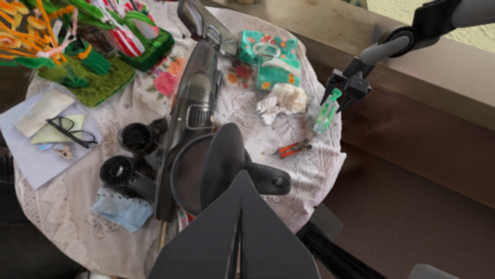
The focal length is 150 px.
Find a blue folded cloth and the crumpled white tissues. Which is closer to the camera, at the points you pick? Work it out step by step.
Blue folded cloth: at (114, 203), depth ≈ 38.6 cm
Crumpled white tissues: at (296, 98), depth ≈ 45.1 cm
Comparison: 38.6 < 45.1
Answer: blue folded cloth
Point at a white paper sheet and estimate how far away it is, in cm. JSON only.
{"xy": [20, 148], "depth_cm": 43.5}
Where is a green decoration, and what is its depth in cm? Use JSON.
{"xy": [90, 83], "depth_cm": 48.4}
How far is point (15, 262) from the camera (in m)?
0.54
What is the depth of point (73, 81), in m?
0.44
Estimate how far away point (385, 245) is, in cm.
109.4
